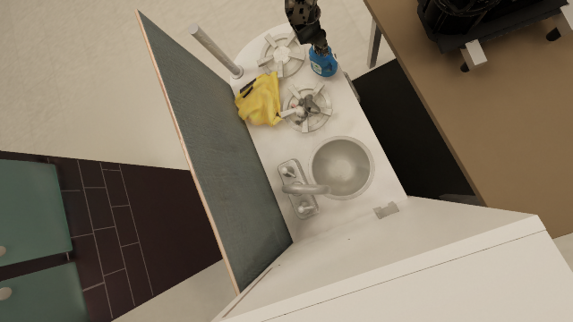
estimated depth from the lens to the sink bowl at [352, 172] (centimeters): 63.0
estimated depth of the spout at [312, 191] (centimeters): 44.1
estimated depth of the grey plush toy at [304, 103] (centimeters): 59.0
